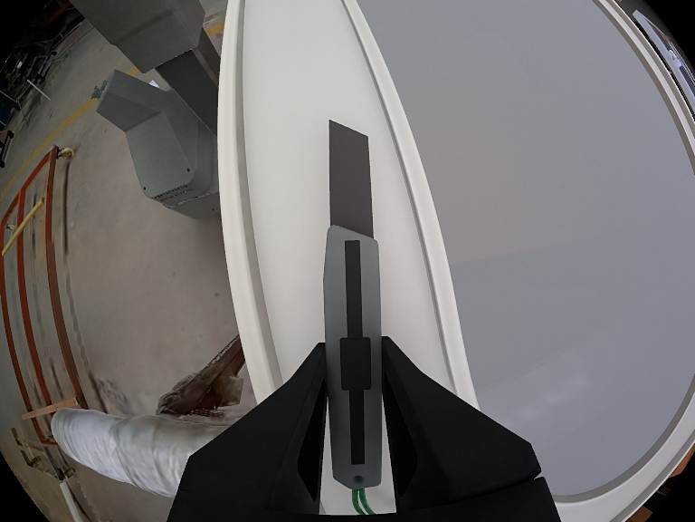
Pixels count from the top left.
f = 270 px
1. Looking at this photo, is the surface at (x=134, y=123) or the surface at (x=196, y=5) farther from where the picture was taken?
the surface at (x=134, y=123)
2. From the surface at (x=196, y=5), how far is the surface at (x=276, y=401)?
75.5 centimeters
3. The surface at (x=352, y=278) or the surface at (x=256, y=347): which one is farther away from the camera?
the surface at (x=256, y=347)
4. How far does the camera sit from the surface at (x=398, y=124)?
14.7 centimeters
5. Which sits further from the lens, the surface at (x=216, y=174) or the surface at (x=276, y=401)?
the surface at (x=216, y=174)
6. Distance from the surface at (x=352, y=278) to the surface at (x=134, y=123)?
89.3 centimeters
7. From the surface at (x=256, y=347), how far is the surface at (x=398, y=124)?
14.9 centimeters
